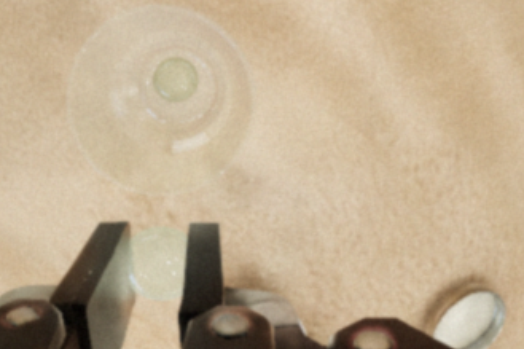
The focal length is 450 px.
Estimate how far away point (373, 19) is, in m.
0.17
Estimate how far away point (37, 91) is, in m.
0.18
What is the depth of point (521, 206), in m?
0.18
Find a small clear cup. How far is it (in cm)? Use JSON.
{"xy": [113, 134], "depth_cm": 14.0}
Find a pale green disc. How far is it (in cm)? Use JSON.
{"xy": [174, 80], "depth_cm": 16.1}
